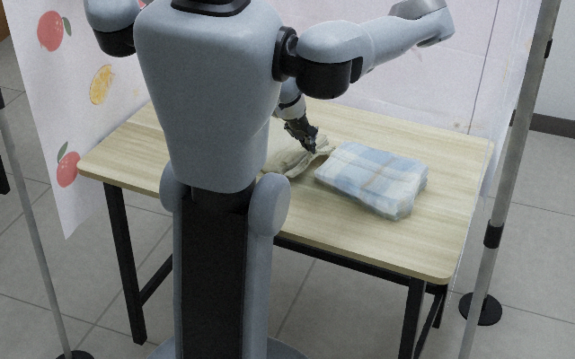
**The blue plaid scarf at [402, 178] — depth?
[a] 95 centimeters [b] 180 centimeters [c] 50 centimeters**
[b] 180 centimeters

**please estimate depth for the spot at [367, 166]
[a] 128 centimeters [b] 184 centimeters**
[b] 184 centimeters

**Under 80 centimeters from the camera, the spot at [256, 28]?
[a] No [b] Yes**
[a] No

